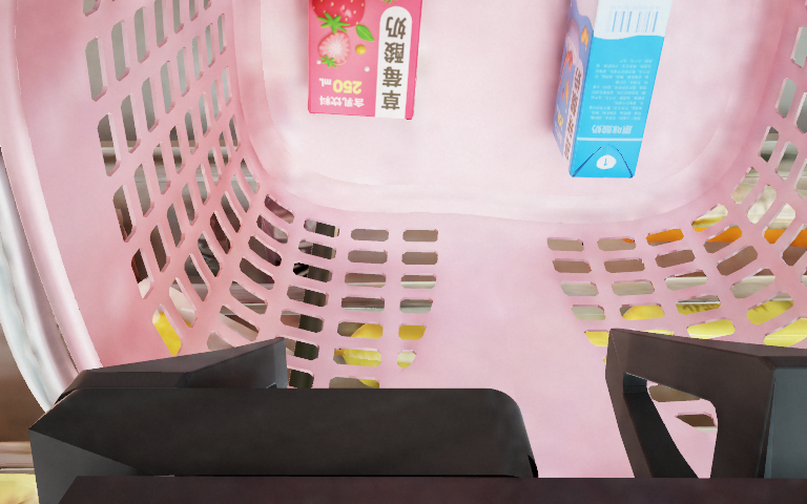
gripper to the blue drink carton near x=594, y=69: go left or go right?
Right, as far as I can tell.
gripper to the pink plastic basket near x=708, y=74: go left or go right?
Right, as far as I can tell.
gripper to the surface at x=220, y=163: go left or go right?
Left, as far as I can tell.
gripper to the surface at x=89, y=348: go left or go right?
Left, as far as I can tell.
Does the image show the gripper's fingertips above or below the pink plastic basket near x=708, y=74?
In the image, the gripper's fingertips are below the pink plastic basket near x=708, y=74.
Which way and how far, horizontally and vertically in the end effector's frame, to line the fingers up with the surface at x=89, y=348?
Move 13.4 cm left and 4.3 cm down.
